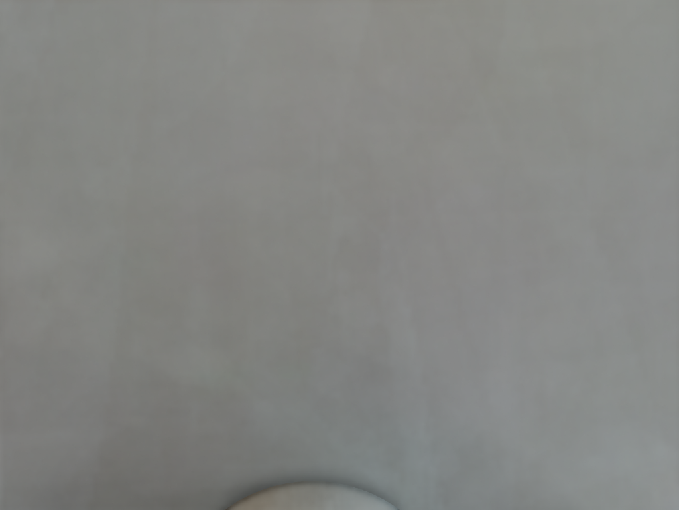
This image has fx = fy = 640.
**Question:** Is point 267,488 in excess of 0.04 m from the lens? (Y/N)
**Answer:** Y

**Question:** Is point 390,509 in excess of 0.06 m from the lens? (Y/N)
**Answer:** Y

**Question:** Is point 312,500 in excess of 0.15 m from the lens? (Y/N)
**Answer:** N

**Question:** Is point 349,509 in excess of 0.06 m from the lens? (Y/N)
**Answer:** Y

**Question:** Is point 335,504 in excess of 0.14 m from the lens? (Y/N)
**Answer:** N

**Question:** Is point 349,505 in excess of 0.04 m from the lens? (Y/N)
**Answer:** Y

